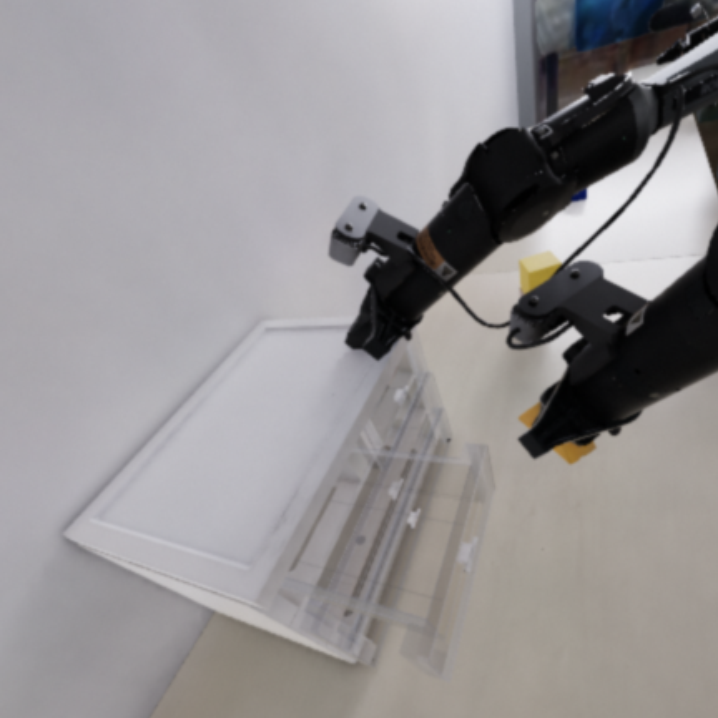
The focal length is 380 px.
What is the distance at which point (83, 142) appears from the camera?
450 millimetres

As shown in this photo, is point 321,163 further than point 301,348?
Yes

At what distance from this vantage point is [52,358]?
1.330ft

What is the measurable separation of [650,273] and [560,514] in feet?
1.971

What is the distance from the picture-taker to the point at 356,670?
0.371m

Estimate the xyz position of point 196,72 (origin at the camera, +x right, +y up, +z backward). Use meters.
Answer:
(-0.168, 0.311, -0.557)

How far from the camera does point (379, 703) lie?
33.6 centimetres

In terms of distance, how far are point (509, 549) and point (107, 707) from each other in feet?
1.594

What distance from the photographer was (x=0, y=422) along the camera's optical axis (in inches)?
14.59

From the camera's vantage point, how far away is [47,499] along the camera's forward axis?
0.386 metres

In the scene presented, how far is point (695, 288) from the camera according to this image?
172 mm

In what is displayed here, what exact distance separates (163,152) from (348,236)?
0.946ft

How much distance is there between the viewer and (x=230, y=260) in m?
0.574

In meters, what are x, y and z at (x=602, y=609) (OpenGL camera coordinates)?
(0.267, -0.272, -0.319)

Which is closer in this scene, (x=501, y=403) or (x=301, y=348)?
(x=301, y=348)

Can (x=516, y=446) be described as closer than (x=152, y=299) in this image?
No

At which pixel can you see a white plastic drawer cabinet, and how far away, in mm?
[290,444], 371 mm

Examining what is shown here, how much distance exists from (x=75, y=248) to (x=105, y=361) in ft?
0.344
